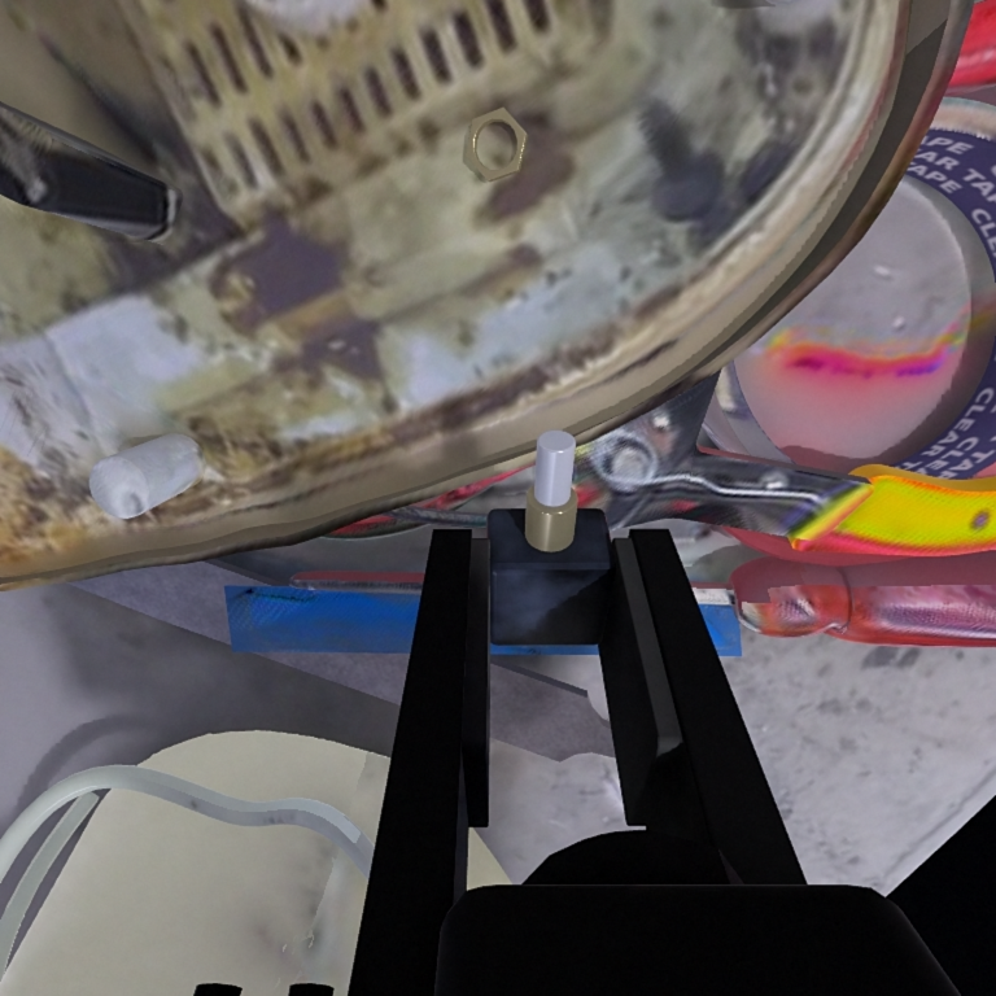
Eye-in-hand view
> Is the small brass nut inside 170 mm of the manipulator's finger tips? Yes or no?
Yes.
